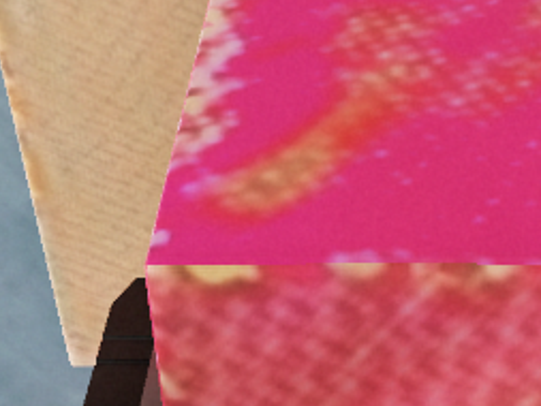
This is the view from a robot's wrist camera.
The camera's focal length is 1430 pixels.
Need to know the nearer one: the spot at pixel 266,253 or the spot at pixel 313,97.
the spot at pixel 266,253
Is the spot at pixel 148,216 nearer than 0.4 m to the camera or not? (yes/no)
yes
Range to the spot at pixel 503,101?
roughly 0.143 m
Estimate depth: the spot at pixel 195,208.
roughly 0.132 m
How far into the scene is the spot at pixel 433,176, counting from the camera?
roughly 0.133 m
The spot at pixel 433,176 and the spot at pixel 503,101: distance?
roughly 0.015 m
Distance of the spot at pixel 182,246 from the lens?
roughly 0.127 m
